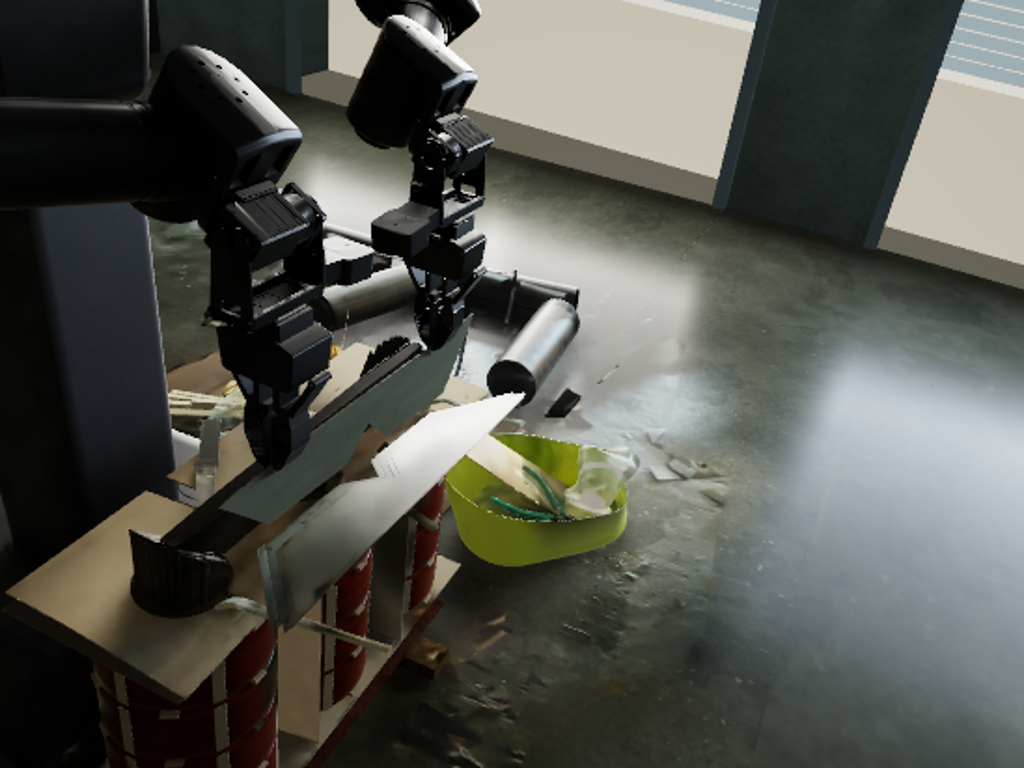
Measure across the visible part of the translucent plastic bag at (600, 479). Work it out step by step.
Actual size ≈ 12.2 cm
Edges: (591, 508), (612, 447)
Apparent size = √((612 - 591)² + (508 - 447)²) = 65 px
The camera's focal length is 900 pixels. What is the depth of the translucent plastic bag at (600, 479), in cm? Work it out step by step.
Depth = focal length · actual size / apparent size = 900 · 12.2 / 65 = 168.9 cm
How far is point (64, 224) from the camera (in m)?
0.940
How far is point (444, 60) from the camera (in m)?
0.948
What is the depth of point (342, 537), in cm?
93.7
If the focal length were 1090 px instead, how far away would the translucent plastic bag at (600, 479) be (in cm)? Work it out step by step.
Depth = focal length · actual size / apparent size = 1090 · 12.2 / 65 = 204.6 cm
